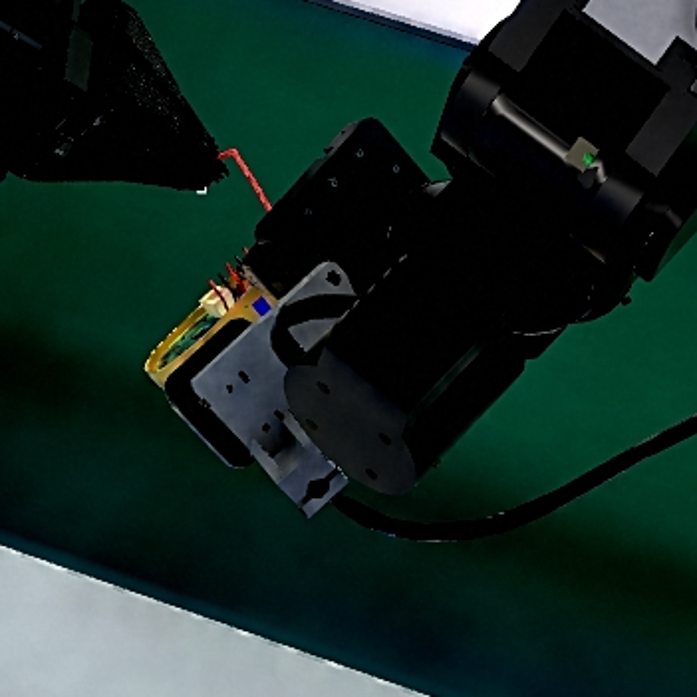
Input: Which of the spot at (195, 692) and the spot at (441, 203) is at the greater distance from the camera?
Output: spot at (195, 692)
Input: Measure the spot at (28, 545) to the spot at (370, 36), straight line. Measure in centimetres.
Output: 27.6
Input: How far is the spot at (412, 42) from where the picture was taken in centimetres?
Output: 115.4
